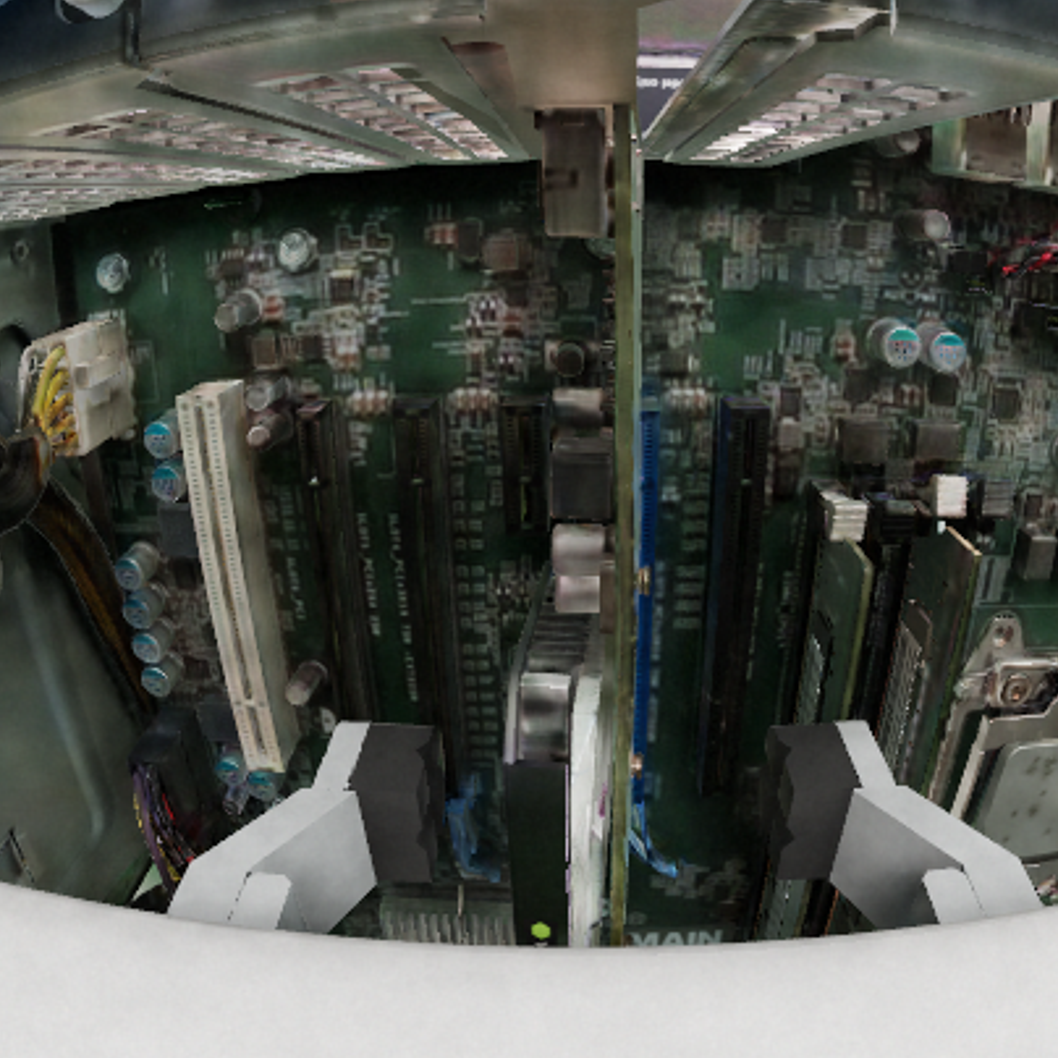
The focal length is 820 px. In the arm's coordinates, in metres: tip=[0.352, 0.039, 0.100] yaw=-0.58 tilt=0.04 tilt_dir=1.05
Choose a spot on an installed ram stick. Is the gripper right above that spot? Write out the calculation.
Installed ram stick: pixel (849, 611)
Spot straight below the gripper: (599, 647)
Gap right in the image ≈ 0.044 m
Gap up in the image ≈ 0.013 m
Image right, in the arm's axes = (cos(yaw), sin(yaw)) = (cos(-0.58), sin(-0.58)) = (0.836, -0.548)
Image up, in the arm's axes = (-sin(yaw), cos(yaw)) = (0.548, 0.836)
Move = gap right * image right + gap up * image up = 0.044 * (0.836, -0.548) + 0.013 * (0.548, 0.836) = (0.044, -0.013) m
Goal = tip + move = (0.352, 0.039) + (0.044, -0.013) = (0.396, 0.026) m
Length of the move = sqrt(0.044^2 + (-0.013)^2) = 0.046 m
Lined up (within 0.02 m)? 0.046 >= 0.02, so no
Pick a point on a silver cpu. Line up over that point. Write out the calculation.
Silver cpu: pixel (1040, 818)
Spot straight below the gripper: (599, 647)
Gap right in the image ≈ 0.117 m
Gap up in the image ≈ -0.060 m
Image right, in the arm's axes = (cos(yaw), sin(yaw)) = (cos(-0.58), sin(-0.58)) = (0.836, -0.548)
Image up, in the arm's axes = (-sin(yaw), cos(yaw)) = (0.548, 0.836)
Move = gap right * image right + gap up * image up = 0.117 * (0.836, -0.548) + (-0.060) * (0.548, 0.836) = (0.065, -0.114) m
Goal = tip + move = (0.352, 0.039) + (0.065, -0.114) = (0.417, -0.075) m
Length of the move = sqrt(0.065^2 + (-0.114)^2) = 0.131 m
Lined up to begin with (within 0.02 m)? 0.131 >= 0.02, so no
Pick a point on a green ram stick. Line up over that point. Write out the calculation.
Green ram stick: pixel (933, 653)
Spot straight below the gripper: (599, 647)
Gap right in the image ≈ 0.064 m
Gap up in the image ≈ 0.001 m
Image right, in the arm's axes = (cos(yaw), sin(yaw)) = (cos(-0.58), sin(-0.58)) = (0.836, -0.548)
Image up, in the arm's axes = (-sin(yaw), cos(yaw)) = (0.548, 0.836)
Move = gap right * image right + gap up * image up = 0.064 * (0.836, -0.548) + 0.001 * (0.548, 0.836) = (0.054, -0.034) m
Goal = tip + move = (0.352, 0.039) + (0.054, -0.034) = (0.406, 0.005) m
Length of the move = sqrt(0.054^2 + (-0.034)^2) = 0.064 m
Lined up to begin with (within 0.02 m)? 0.064 >= 0.02, so no
